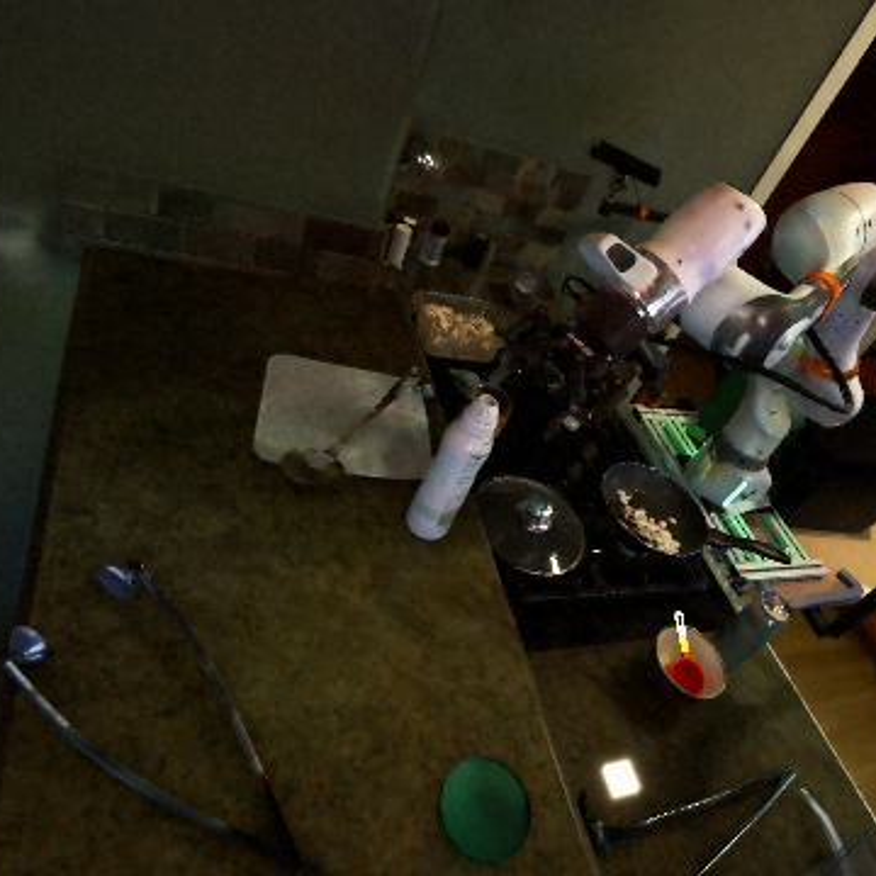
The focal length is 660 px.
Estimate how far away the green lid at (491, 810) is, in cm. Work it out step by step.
Actual size ≈ 8.6 cm
Edge pixels: (438, 810), (530, 810)
Size in the image = 530 − 438 = 92 px
Distance = focal length × actual size / size in the image = 660 × 8.6 / 92 = 61.7 cm
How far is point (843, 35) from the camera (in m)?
1.607
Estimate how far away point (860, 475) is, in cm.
144.6
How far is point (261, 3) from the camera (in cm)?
78.4
